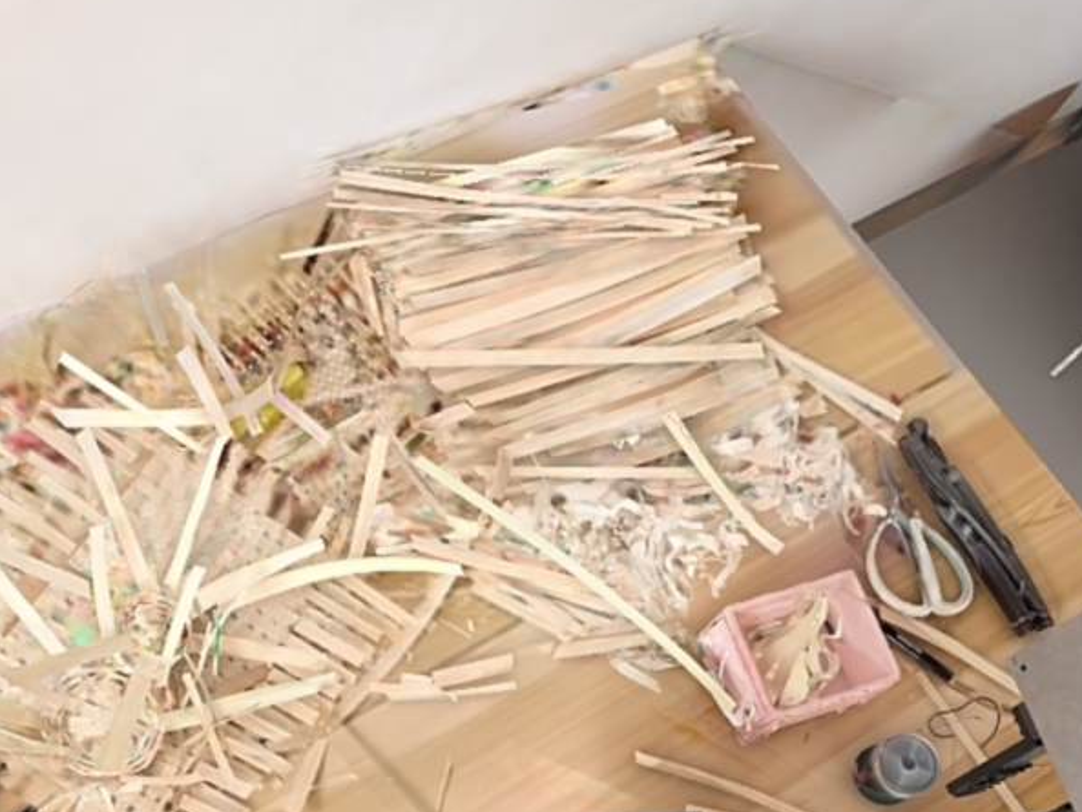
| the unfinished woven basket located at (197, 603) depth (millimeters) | 1113 |
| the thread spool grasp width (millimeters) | 43 |
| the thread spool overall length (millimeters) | 62 |
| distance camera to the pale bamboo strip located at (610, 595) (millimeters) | 1176 |
